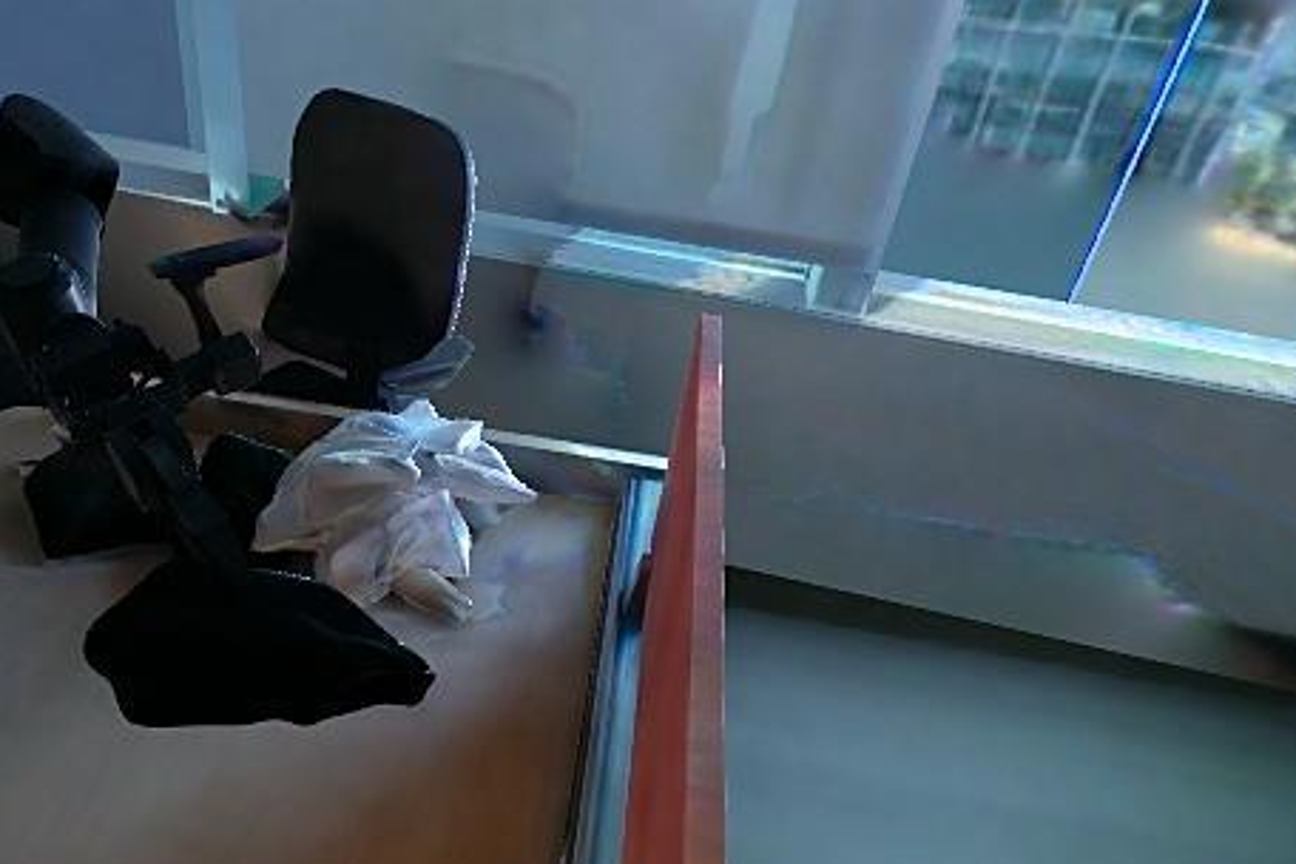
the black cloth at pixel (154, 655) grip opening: 12 cm
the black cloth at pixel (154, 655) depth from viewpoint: 73 cm
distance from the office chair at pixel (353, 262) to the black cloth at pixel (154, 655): 127 cm
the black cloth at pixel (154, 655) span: 24 cm
